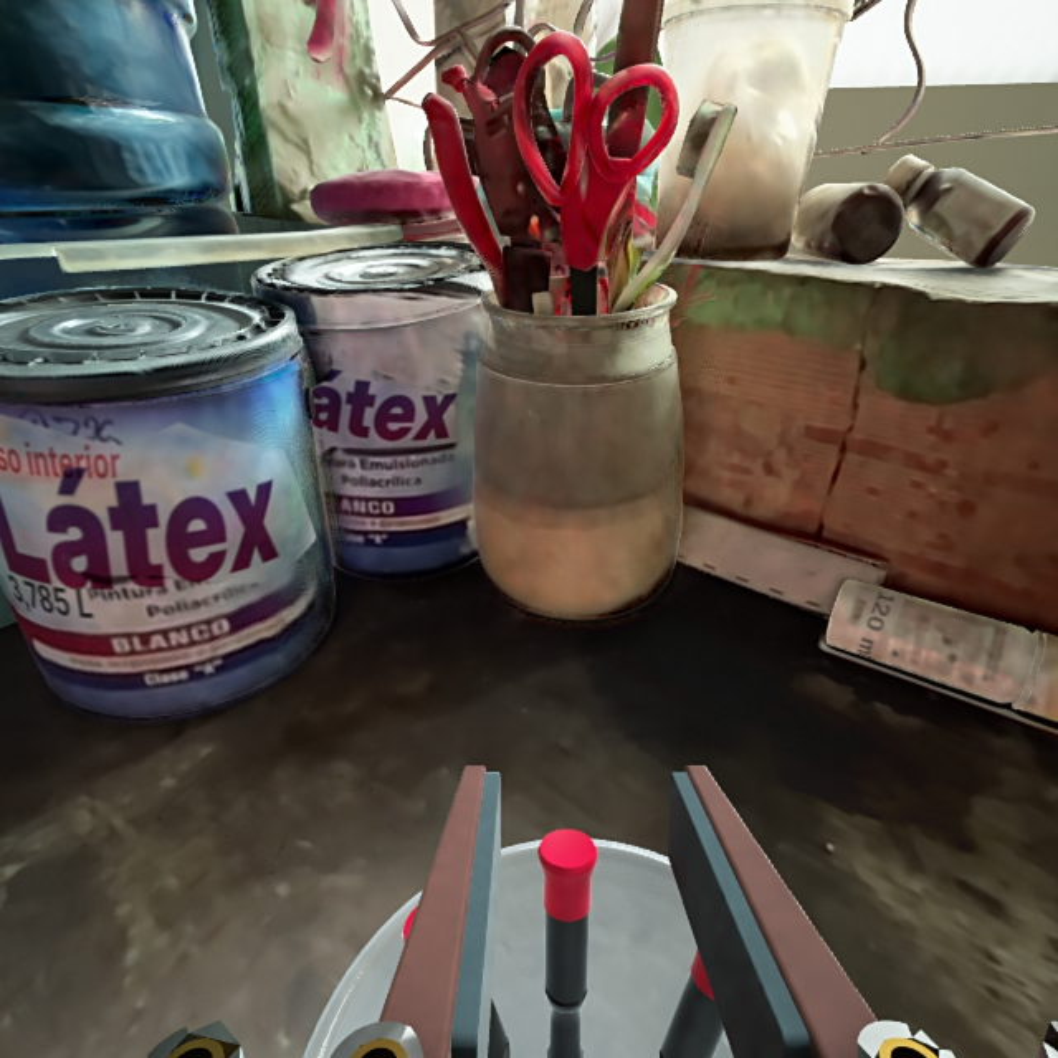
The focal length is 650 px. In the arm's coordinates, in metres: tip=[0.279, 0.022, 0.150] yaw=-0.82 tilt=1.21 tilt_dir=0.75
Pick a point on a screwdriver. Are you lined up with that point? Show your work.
Screwdriver: at (571, 936)
Spot straight below the gripper: (574, 957)
Error right in the picture ≈ -0.001 m
Error up in the picture ≈ 0.002 m
Picture right, in the arm's axes = (cos(yaw), sin(yaw)) = (cos(-0.82), sin(-0.82)) = (0.682, -0.731)
Picture up, in the arm's axes = (-sin(yaw), cos(yaw)) = (0.731, 0.682)
Move = error right × picture right + error up × picture up = -0.001 × (0.682, -0.731) + 0.002 × (0.731, 0.682) = (0.001, 0.002) m
Target = tip + move = (0.279, 0.022) + (0.001, 0.002) = (0.280, 0.024) m
Distance to move = √(0.001² + 0.002²) = 0.002 m
Lined up (within 0.02 m)? 0.002 < 0.02, so yes
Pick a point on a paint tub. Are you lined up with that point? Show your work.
Paint tub: at (205, 599)
Spot straight below the gripper: (574, 957)
Error right in the picture ≈ -0.174 m
Error up in the picture ≈ 0.183 m
Picture right, in the arm's axes = (cos(yaw), sin(yaw)) = (cos(-0.82), sin(-0.82)) = (0.682, -0.731)
Picture up, in the arm's axes = (-sin(yaw), cos(yaw)) = (0.731, 0.682)
Move = error right × picture right + error up × picture up = -0.174 × (0.682, -0.731) + 0.183 × (0.731, 0.682) = (0.015, 0.252) m
Target = tip + move = (0.279, 0.022) + (0.015, 0.252) = (0.294, 0.274) m
Distance to move = √(0.015² + 0.252²) = 0.252 m
Lined up (within 0.02 m)? 0.252 ≥ 0.02, so no
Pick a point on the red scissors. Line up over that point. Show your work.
Red scissors: at (597, 207)
Spot straight below the gripper: (574, 957)
Error right in the picture ≈ 0.020 m
Error up in the picture ≈ 0.241 m
Picture right, in the arm's axes = (cos(yaw), sin(yaw)) = (cos(-0.82), sin(-0.82)) = (0.682, -0.731)
Picture up, in the arm's axes = (-sin(yaw), cos(yaw)) = (0.731, 0.682)
Move = error right × picture right + error up × picture up = 0.020 × (0.682, -0.731) + 0.241 × (0.731, 0.682) = (0.190, 0.150) m
Target = tip + move = (0.279, 0.022) + (0.190, 0.150) = (0.469, 0.172) m
Distance to move = √(0.190² + 0.150²) = 0.242 m
Already lined up (within 0.02 m)? 0.242 ≥ 0.02, so no
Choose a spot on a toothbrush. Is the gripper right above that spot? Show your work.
Toothbrush: at (696, 149)
Spot straight below the gripper: (574, 957)
Error right in the picture ≈ 0.070 m
Error up in the picture ≈ 0.280 m
Picture right, in the arm's axes = (cos(yaw), sin(yaw)) = (cos(-0.82), sin(-0.82)) = (0.682, -0.731)
Picture up, in the arm's axes = (-sin(yaw), cos(yaw)) = (0.731, 0.682)
Move = error right × picture right + error up × picture up = 0.070 × (0.682, -0.731) + 0.280 × (0.731, 0.682) = (0.252, 0.140) m
Target = tip + move = (0.279, 0.022) + (0.252, 0.140) = (0.531, 0.162) m
Distance to move = √(0.252² + 0.140²) = 0.288 m
Lined up (within 0.02 m)? 0.288 ≥ 0.02, so no
